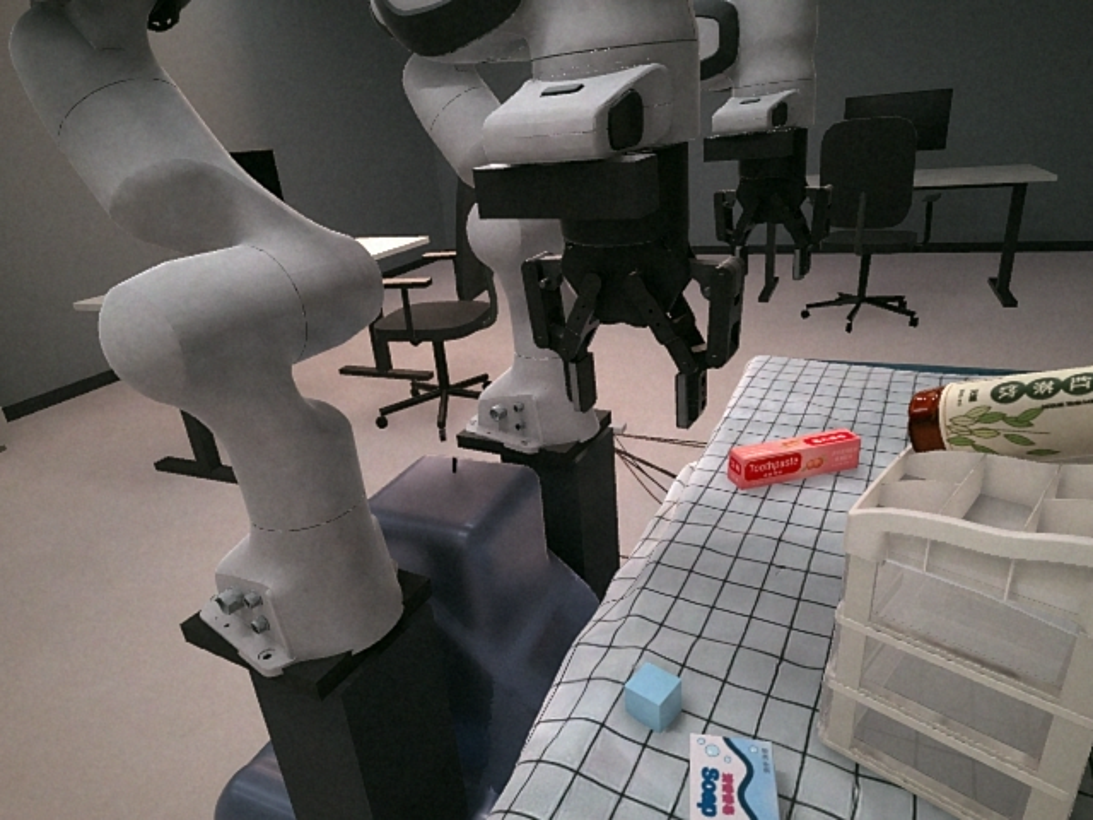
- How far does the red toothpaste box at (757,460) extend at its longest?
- 0.186 m
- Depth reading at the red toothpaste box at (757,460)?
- 0.907 m
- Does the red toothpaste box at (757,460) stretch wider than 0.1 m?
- nope
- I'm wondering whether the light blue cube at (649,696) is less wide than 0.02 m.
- nope
